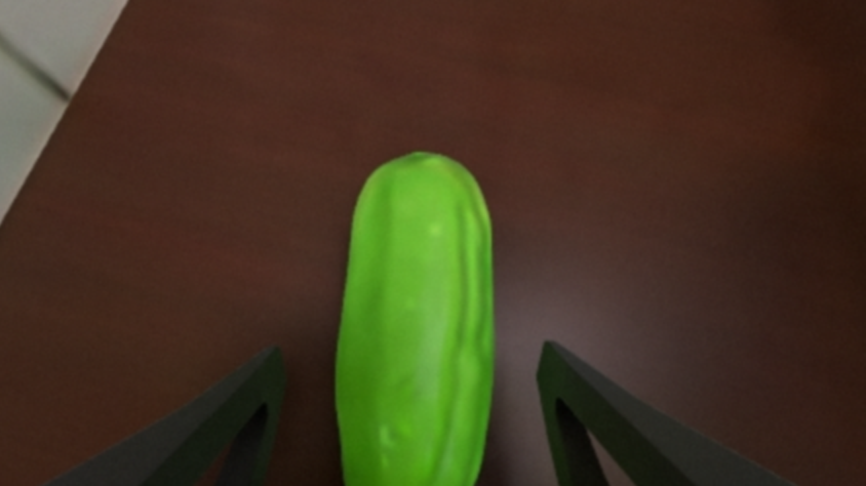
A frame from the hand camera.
In which direction and by how much should the end effector translate sideways to align with the surface at x=586, y=241 (cm)?
7.1 centimetres right
how far forward along the tool axis is the surface at x=845, y=129 relative to the finger tips
(in cm)
10.2 centimetres
For the next grasp on the surface at x=845, y=129, shift left or shift right?
right
